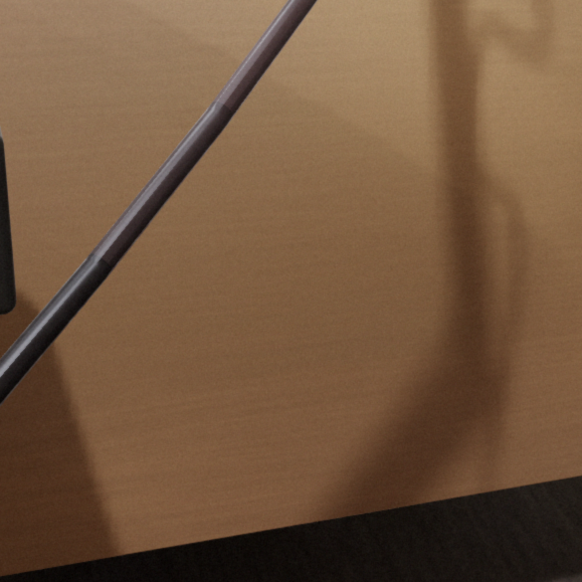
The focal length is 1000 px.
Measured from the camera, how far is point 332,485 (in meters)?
0.886

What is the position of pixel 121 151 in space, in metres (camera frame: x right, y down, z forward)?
(-0.114, -0.094, 0.665)

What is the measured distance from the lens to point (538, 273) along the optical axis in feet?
2.720

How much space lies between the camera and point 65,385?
29.55 inches

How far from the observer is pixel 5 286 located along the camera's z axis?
28.2 centimetres

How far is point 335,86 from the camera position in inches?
27.00

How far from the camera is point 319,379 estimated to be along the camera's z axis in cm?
82.0

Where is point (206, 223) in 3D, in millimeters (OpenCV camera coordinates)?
(-61, -49, 713)

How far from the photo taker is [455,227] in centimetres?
78.0

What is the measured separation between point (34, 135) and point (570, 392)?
531 mm

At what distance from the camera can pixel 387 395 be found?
850mm

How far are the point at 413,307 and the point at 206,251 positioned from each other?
185mm

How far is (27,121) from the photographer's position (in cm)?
63.5

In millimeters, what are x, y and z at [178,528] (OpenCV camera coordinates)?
(-94, 197, 859)
